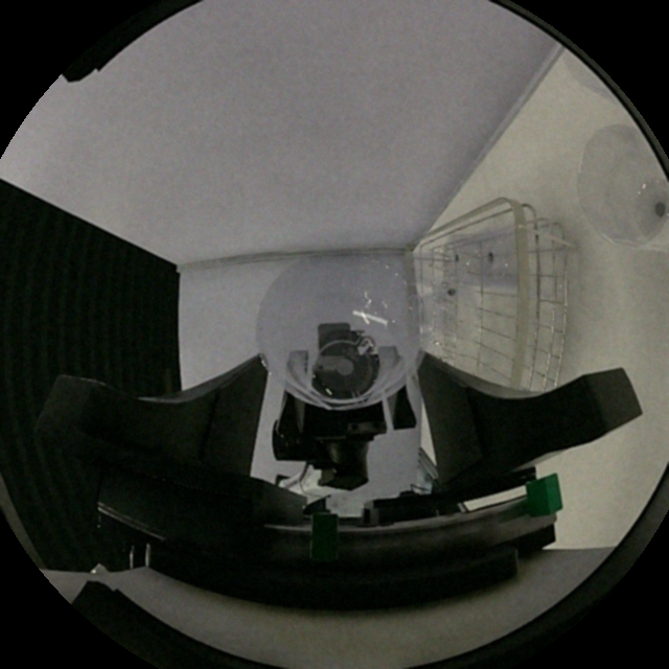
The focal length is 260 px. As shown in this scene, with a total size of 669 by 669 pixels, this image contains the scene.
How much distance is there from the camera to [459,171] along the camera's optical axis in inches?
16.86

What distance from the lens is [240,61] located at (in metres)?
0.175

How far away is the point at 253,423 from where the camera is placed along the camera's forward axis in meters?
0.124

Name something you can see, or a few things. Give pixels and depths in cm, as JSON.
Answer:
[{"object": "clear cup", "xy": [320, 327], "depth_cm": 19.2}, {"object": "wire dish rack", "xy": [523, 268], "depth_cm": 17.9}]

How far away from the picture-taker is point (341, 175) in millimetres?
468

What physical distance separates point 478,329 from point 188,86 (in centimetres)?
63.2

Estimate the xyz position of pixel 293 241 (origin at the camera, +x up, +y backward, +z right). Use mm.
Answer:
(309, -826, -138)

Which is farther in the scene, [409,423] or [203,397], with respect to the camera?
[409,423]

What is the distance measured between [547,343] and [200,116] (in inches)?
23.09

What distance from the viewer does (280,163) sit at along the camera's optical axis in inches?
16.33

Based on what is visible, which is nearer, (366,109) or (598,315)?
(598,315)

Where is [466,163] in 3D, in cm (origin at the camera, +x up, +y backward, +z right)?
(34.3, -39.6, 26.5)

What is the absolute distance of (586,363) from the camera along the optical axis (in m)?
0.188

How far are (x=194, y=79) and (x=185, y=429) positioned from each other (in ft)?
1.317

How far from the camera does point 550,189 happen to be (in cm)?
20.7

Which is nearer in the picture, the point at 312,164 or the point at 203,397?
the point at 203,397

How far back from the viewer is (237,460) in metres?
0.101

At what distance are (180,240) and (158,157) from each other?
0.416 m
